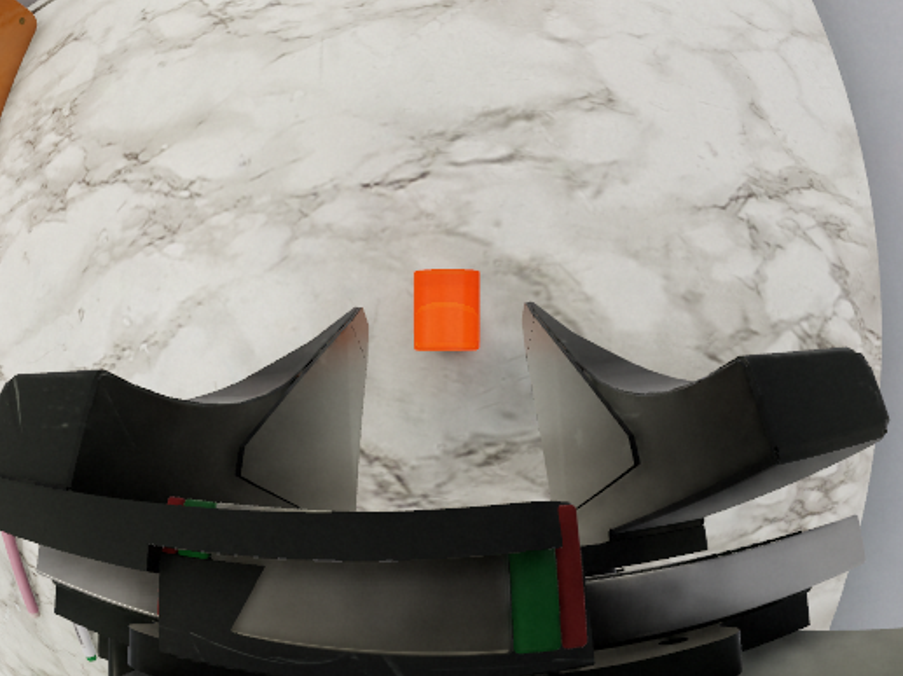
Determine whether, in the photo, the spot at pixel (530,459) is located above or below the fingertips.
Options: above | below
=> below
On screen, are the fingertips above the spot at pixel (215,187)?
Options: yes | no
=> no
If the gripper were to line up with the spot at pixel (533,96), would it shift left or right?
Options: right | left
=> right
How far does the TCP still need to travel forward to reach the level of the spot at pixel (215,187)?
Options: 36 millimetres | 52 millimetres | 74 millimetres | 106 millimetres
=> 74 millimetres
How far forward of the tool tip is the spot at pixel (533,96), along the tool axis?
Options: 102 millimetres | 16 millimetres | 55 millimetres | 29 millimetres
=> 102 millimetres
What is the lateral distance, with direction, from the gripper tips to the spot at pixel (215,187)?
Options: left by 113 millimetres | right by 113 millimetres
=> left by 113 millimetres
